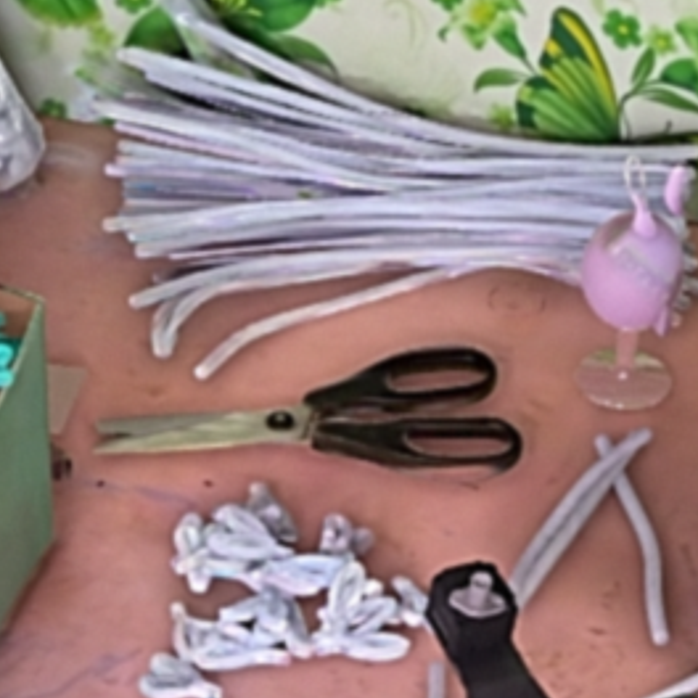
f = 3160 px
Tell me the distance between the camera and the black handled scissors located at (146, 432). Approximately 1.58 m
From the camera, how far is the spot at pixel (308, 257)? Approximately 1.68 m
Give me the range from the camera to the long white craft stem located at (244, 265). Approximately 1.68 m
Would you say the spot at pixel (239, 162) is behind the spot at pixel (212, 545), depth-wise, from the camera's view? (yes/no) Yes
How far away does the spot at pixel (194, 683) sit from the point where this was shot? Approximately 1.43 m
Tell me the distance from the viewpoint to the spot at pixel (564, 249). Approximately 1.69 m
